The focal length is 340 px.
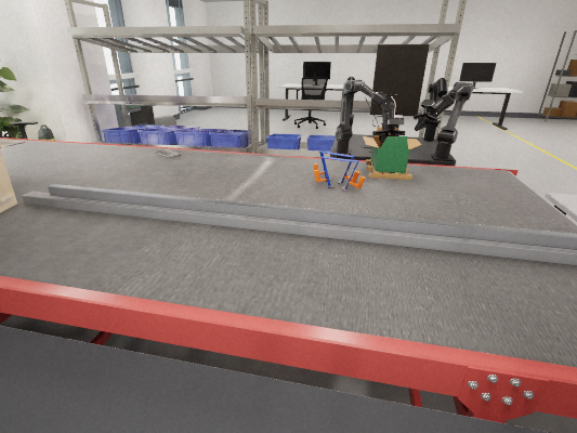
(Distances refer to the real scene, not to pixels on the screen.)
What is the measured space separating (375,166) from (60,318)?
140.0 cm

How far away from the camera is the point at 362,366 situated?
72.5cm

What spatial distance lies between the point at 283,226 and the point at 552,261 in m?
0.791

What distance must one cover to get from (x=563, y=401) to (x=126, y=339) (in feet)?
5.759

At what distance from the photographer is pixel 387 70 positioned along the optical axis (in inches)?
84.44

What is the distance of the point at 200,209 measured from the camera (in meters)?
1.183

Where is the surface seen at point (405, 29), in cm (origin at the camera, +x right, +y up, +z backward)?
(106.2, 169.8, -310.9)

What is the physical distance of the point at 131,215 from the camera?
123.1 centimetres

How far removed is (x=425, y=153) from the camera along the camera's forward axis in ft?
7.226

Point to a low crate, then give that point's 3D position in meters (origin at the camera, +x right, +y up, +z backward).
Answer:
[294,139], at (0.069, 0.840, -3.682)

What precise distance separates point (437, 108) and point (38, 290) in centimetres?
187.3

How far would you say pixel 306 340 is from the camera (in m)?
0.725

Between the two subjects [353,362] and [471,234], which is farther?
[471,234]

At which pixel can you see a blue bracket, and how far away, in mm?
[317,179], 1540 mm

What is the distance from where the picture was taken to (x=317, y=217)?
3.623ft

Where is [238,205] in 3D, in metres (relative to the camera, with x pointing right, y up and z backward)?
(-0.170, 0.038, -1.147)

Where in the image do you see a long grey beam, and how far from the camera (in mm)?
[227,209], 1161 mm

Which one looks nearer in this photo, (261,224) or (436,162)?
(261,224)

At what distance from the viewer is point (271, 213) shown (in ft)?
3.720

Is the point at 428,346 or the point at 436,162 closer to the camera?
the point at 428,346
